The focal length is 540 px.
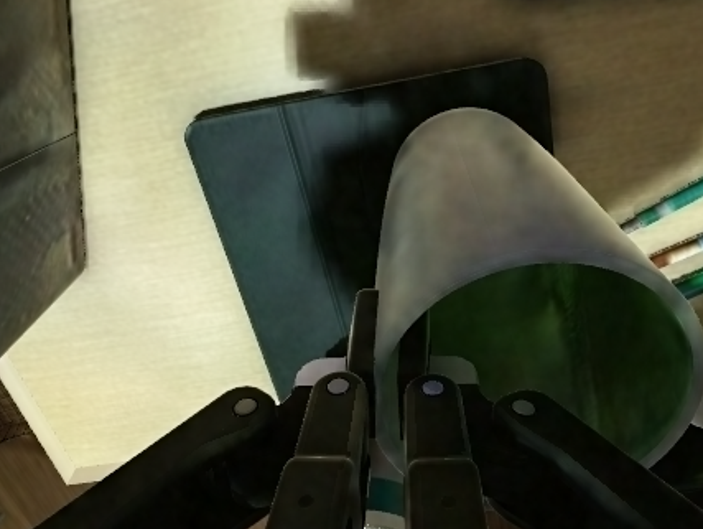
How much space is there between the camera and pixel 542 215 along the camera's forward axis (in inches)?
4.99

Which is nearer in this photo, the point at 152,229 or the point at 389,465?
the point at 389,465

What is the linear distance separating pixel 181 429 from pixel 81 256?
0.868 feet

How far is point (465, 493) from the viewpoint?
8.9 cm

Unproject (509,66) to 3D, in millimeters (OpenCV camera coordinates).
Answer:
(79, -98, 253)

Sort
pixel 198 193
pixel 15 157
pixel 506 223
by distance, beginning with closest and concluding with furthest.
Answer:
pixel 506 223
pixel 15 157
pixel 198 193

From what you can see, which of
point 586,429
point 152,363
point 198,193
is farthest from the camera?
point 152,363

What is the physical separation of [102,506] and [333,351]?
25.3cm

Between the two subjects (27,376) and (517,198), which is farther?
(27,376)

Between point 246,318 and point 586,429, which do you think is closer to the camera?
point 586,429

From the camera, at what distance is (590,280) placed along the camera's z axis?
0.19 m

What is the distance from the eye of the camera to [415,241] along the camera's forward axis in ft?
0.47

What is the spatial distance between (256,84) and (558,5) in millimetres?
161

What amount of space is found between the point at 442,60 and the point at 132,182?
7.42 inches

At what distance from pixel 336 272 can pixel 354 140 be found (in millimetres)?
81

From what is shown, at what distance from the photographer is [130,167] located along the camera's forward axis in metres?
0.32

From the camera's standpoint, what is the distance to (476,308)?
229mm

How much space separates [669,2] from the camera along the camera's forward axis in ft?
0.79

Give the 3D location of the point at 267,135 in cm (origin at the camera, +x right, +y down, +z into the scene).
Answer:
(-4.3, -6.8, 28.5)

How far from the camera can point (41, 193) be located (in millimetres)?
286

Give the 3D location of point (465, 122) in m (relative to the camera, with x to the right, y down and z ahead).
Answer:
(0.047, -0.058, 0.212)

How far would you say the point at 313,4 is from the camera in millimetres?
262

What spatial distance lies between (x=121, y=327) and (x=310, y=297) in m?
0.13
